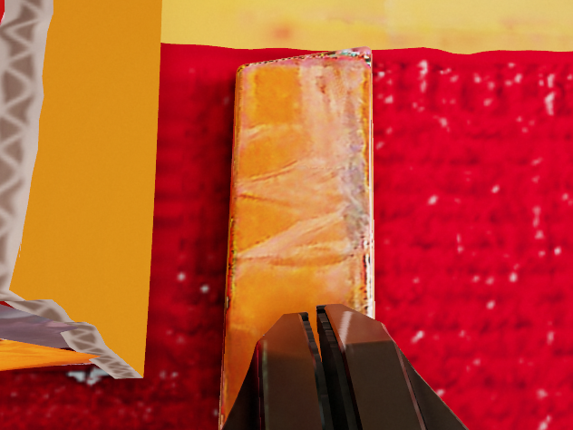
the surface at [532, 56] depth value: 0.133 m
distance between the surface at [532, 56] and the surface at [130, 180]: 0.092 m
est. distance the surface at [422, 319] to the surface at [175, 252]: 0.051 m
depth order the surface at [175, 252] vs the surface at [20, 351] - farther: The surface at [175, 252]
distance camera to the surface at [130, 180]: 0.101 m
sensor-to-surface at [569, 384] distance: 0.114 m
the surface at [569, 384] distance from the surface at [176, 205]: 0.087 m
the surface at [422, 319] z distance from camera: 0.117 m
